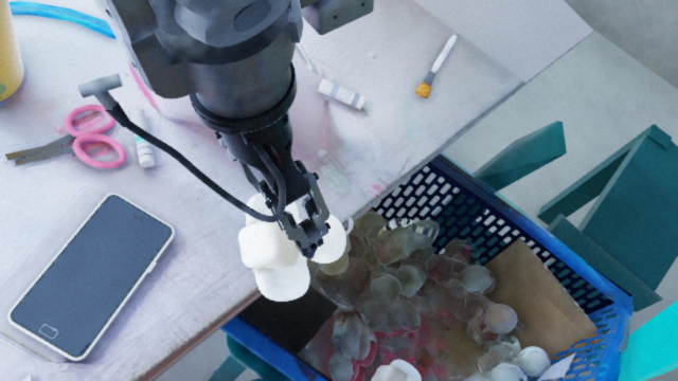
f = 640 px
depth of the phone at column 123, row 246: 63 cm
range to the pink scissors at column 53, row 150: 66 cm
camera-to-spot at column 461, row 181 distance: 98 cm
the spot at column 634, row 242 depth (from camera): 125 cm
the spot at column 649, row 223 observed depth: 128 cm
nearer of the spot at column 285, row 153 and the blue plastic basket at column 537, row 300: the spot at column 285, row 153
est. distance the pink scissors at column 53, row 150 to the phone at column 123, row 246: 13 cm
